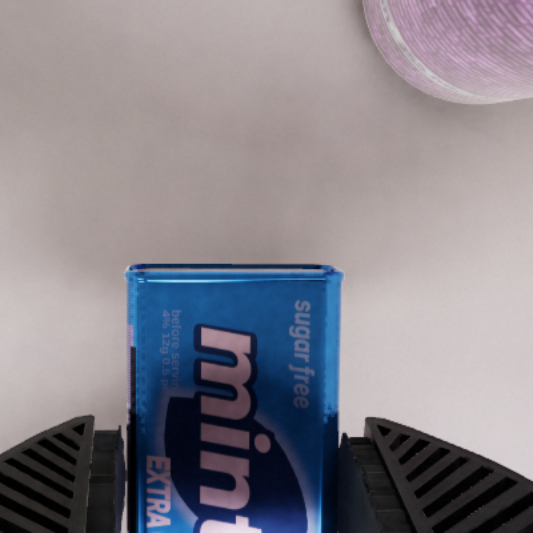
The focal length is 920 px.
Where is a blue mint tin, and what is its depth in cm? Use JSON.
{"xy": [195, 465], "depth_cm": 16.6}
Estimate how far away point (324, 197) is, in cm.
23.3
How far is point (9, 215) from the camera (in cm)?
23.5
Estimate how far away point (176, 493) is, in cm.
16.6
